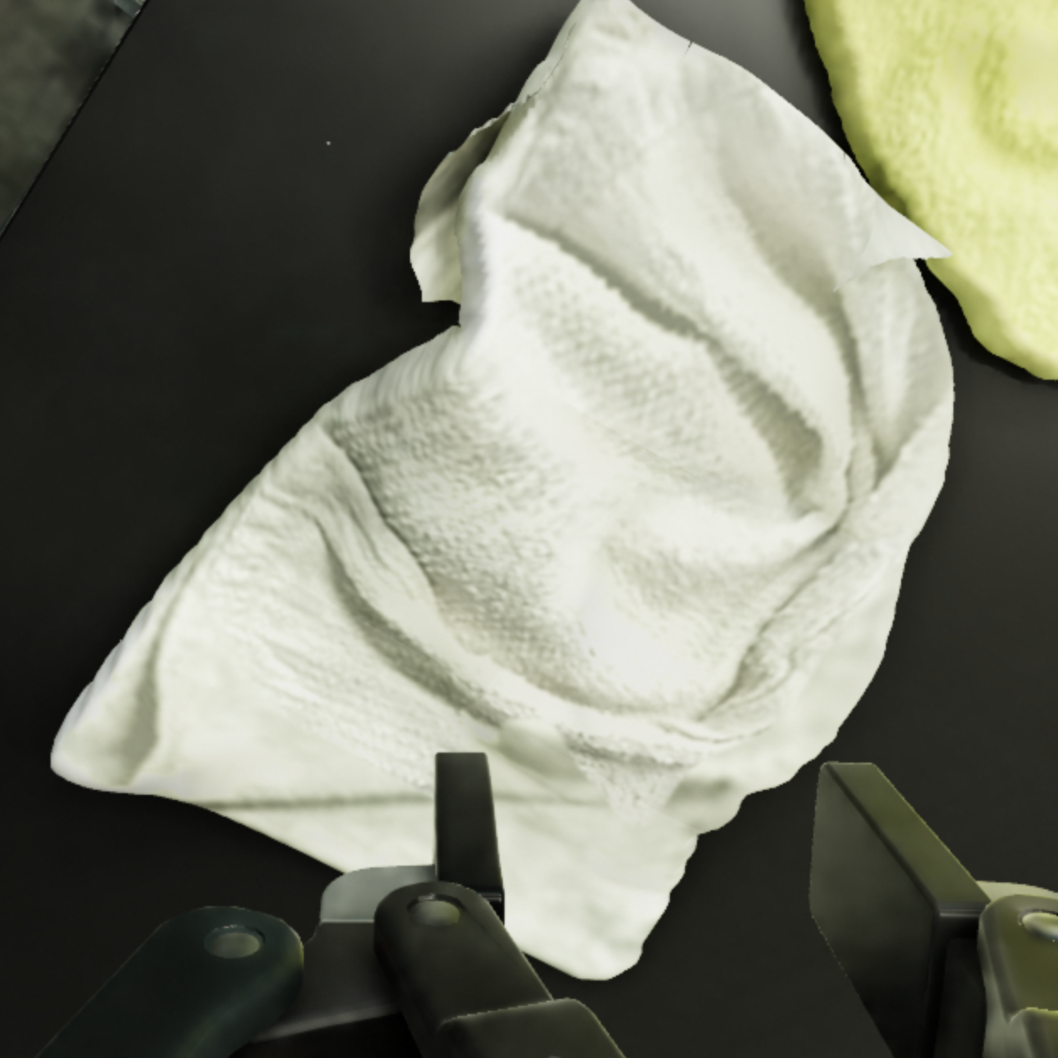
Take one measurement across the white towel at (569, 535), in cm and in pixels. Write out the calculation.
Real size ~ 16.6 cm
Edge pixels: (348, 386), (843, 721)
Apparent size = sqrt((843 - 348)**2 + (721 - 386)**2) = 598 px
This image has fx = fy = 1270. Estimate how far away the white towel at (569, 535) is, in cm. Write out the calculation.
Depth = focal length * real size / apparent size = 1270 * 16.6 / 598 = 35.3 cm
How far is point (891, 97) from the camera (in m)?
0.338
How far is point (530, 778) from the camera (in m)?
0.382
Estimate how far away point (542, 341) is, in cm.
32.5
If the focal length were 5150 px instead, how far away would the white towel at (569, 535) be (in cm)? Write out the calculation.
Depth = focal length * real size / apparent size = 5150 * 16.6 / 598 = 143.0 cm
